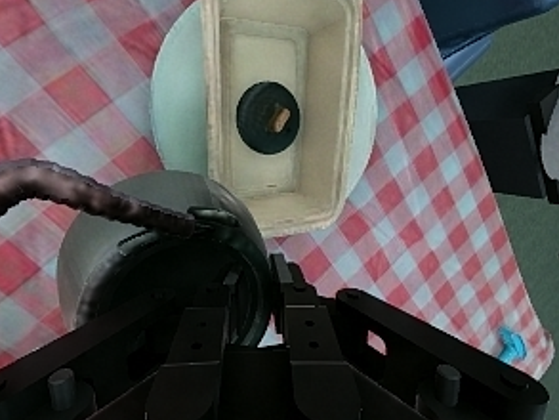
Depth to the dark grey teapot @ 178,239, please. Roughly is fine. 12 cm
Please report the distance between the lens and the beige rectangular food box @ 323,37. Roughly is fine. 26 cm
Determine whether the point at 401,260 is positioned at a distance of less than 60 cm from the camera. yes
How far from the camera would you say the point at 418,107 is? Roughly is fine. 36 cm
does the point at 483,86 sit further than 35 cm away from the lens yes
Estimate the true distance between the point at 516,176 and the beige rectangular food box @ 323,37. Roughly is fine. 42 cm
